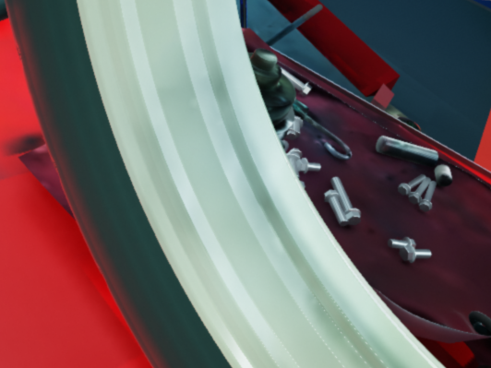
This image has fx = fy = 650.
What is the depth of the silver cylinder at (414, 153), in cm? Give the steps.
Actual size ≈ 4.9 cm
Edges: (376, 142), (437, 160)
Size in pixels = √((437 − 376)² + (160 − 142)²) = 64 px
Distance = focal length × actual size ÷ size in pixels = 650 × 4.9 ÷ 64 = 49.8 cm
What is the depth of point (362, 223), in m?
0.434
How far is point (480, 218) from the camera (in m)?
0.482
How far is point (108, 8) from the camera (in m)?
0.217
